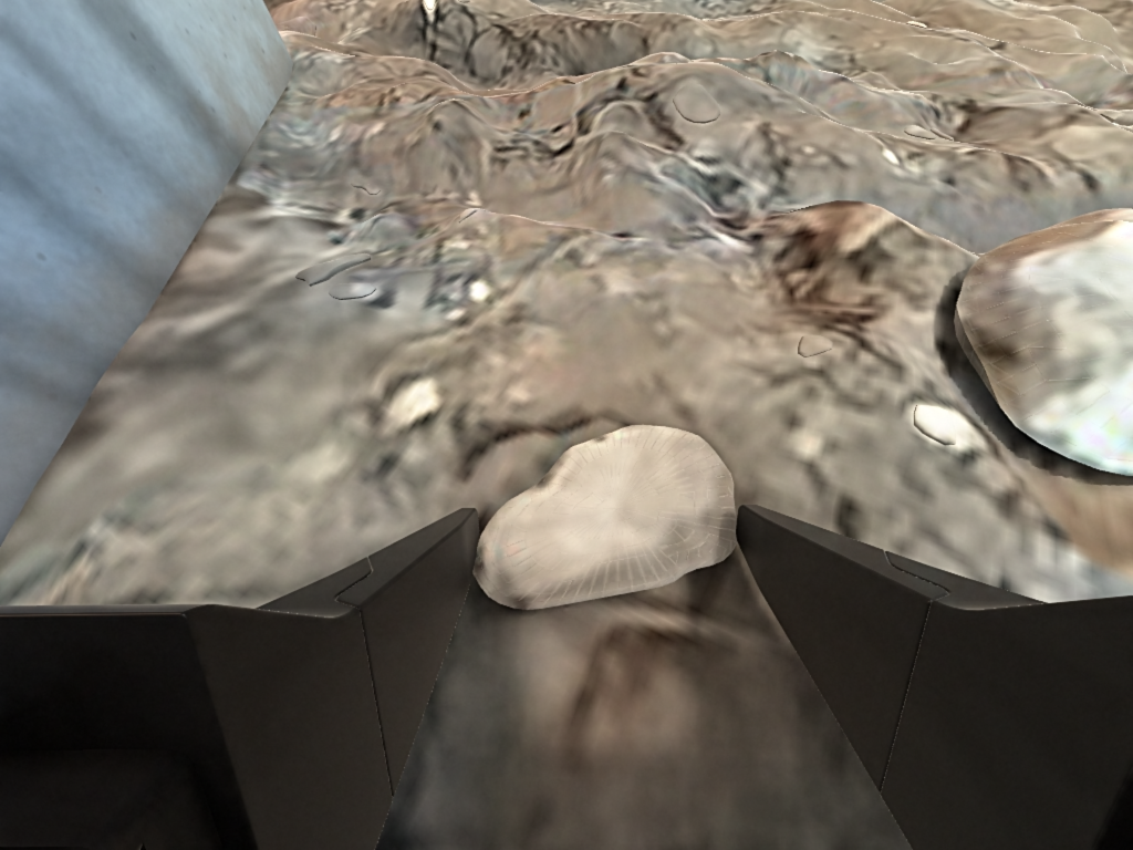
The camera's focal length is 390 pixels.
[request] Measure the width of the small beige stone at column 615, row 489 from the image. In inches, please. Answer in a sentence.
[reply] Measured across, the small beige stone at column 615, row 489 comes to 1.7 inches.
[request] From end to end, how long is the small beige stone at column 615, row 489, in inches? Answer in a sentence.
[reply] The longest side of the small beige stone at column 615, row 489 is approximately 2.9 inches.
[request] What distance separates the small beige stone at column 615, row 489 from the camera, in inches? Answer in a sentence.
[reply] The small beige stone at column 615, row 489 has a depth from the camera of 4.4 inches.
